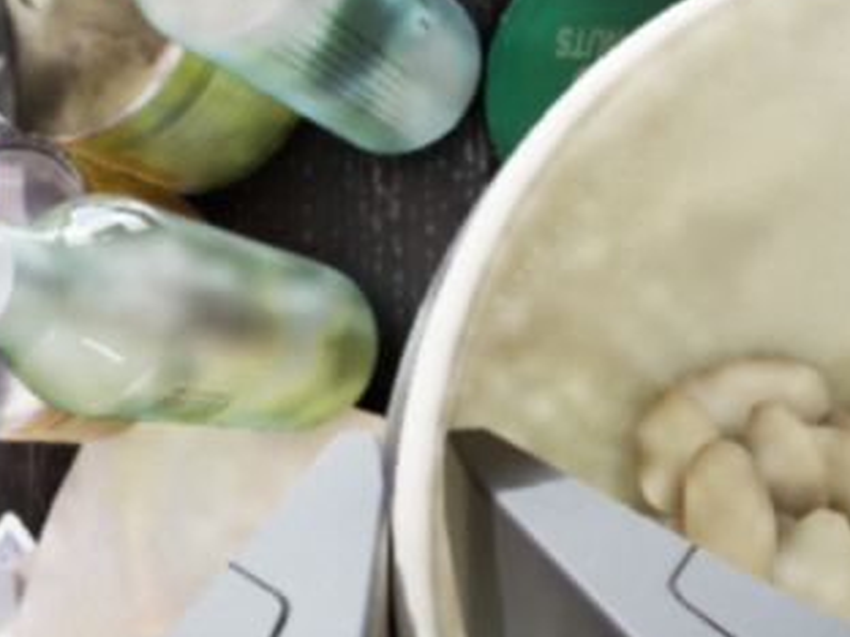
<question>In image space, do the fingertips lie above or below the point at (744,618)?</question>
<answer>The fingertips appear above the point at (744,618) in the image.</answer>
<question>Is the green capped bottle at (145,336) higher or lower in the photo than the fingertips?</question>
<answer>In the photo, the green capped bottle at (145,336) appears higher than the fingertips.</answer>
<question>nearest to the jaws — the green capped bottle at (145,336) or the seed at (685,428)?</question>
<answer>Comparing the green capped bottle at (145,336) with the seed at (685,428), the fingertips are nearer to the seed.</answer>
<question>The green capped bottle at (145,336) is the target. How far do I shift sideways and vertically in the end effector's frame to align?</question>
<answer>To center the green capped bottle at (145,336) on the tool axis, the gripper moves 3.9 cm to the left and 2.4 cm down.</answer>
